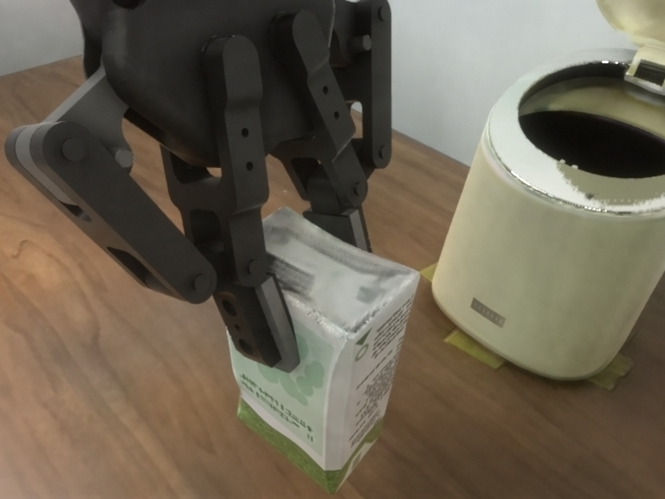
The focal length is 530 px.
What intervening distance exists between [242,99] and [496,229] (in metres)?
0.217

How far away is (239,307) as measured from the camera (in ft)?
0.529

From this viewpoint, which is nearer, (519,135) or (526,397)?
(519,135)

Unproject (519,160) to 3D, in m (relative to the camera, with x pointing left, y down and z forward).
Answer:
(-0.102, -0.049, 0.298)

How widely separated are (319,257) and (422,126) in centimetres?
53.2

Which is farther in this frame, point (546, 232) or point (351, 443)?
point (546, 232)

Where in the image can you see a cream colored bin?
(598, 142)

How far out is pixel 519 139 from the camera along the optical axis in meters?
0.308

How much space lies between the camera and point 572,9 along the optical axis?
0.502 m

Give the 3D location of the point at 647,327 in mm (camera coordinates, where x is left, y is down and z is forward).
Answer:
(-226, 56, 398)

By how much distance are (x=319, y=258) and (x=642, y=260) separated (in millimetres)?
199

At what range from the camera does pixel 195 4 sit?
13.1cm

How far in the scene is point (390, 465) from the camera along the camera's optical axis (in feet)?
1.004

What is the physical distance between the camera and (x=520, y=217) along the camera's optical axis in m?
0.299

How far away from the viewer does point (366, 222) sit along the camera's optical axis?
1.544 ft

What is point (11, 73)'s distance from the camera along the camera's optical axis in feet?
2.168

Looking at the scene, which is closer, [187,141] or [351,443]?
[187,141]

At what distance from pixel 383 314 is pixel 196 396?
0.671 ft
